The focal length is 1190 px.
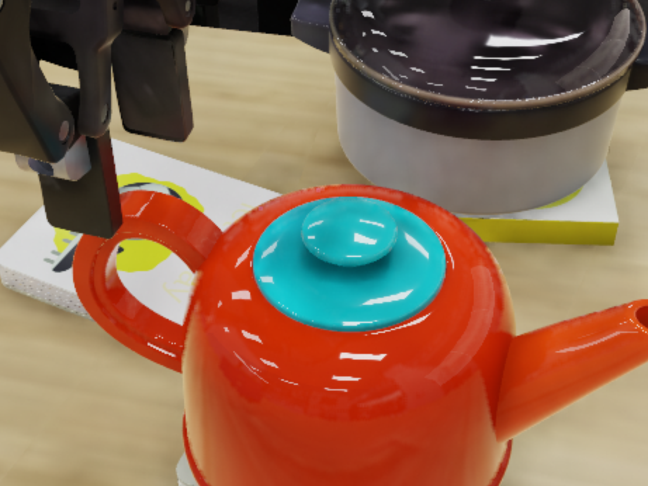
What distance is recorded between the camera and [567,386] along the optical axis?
336 millimetres

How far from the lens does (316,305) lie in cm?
33.1

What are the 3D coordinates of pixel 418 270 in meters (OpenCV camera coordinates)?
(0.027, 0.008, 0.340)

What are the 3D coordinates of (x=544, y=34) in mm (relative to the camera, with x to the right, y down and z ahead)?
(84, -80, 461)

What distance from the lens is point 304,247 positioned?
347 millimetres

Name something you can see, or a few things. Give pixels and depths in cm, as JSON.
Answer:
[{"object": "cookware", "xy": [444, 18], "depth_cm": 46.9}, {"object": "red teapot", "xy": [321, 431], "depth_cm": 32.4}, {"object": "grey pot", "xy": [458, 179], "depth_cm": 47.8}]

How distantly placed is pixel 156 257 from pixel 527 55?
0.164 meters

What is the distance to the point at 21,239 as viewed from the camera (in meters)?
0.483

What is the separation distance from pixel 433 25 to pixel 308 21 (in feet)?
0.194

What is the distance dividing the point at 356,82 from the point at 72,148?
0.191 m

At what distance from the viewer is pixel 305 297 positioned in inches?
13.10

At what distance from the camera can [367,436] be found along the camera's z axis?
325mm

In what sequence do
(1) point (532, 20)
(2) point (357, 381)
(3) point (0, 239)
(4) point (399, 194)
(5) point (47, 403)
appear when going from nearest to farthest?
(2) point (357, 381)
(4) point (399, 194)
(5) point (47, 403)
(1) point (532, 20)
(3) point (0, 239)

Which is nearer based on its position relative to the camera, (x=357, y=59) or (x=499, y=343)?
(x=499, y=343)

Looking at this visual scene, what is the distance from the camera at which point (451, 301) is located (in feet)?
1.106

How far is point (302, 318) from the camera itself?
12.96 inches

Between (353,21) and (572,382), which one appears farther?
(353,21)

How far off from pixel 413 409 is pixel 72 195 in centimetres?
11.1
